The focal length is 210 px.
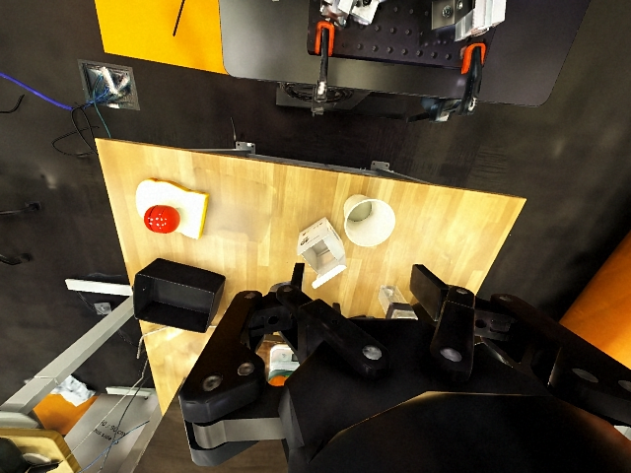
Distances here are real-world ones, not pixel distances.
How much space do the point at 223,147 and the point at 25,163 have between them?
1.005 m

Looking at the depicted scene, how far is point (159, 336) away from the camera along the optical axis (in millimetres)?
607

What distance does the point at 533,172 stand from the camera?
1172 mm

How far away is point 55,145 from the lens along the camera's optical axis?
1048 mm

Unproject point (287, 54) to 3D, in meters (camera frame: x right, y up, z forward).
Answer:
(-0.048, 0.309, 0.361)

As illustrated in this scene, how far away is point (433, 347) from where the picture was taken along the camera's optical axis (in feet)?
0.233

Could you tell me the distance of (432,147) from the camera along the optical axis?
110.4 centimetres

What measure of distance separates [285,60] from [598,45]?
1555 mm

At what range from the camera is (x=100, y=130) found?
3.374 feet

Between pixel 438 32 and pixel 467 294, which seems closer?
pixel 467 294

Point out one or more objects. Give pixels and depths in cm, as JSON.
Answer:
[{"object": "white box", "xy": [325, 258], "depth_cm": 47.4}, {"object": "black open box", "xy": [169, 283], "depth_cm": 52.9}, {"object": "white cup", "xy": [360, 223], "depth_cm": 47.0}, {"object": "red tomato", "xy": [156, 211], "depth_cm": 40.0}]

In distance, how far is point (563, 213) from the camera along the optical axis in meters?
1.273

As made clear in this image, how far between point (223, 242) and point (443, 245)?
20.79 inches

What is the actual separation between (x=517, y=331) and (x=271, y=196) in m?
0.424

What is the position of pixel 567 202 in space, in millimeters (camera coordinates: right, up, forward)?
(1476, 199, 1246)

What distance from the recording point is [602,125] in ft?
3.569

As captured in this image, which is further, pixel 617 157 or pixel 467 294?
pixel 617 157

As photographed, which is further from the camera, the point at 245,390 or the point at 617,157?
the point at 617,157
